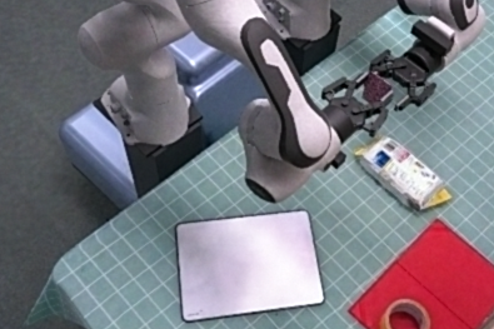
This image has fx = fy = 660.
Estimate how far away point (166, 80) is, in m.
1.400
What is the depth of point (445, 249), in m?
1.501
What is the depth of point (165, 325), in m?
1.345
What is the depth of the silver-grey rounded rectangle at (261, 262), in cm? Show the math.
Real span: about 30.2 cm
Opposite edges: (177, 273), (317, 255)
Span in the image = sqrt((317 - 177)^2 + (273 - 255)^2) = 141 px
Distance from the camera = focal length * real span / span in the image = 660 * 30.2 / 141 = 141.4 cm
